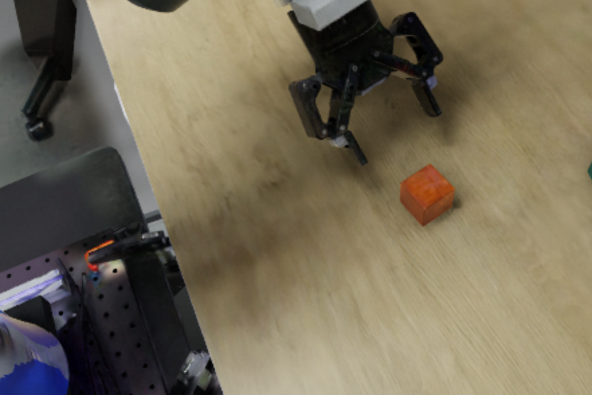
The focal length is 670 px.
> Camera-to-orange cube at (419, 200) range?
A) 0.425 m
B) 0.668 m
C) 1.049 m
B
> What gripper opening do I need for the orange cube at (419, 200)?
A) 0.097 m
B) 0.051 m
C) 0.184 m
B
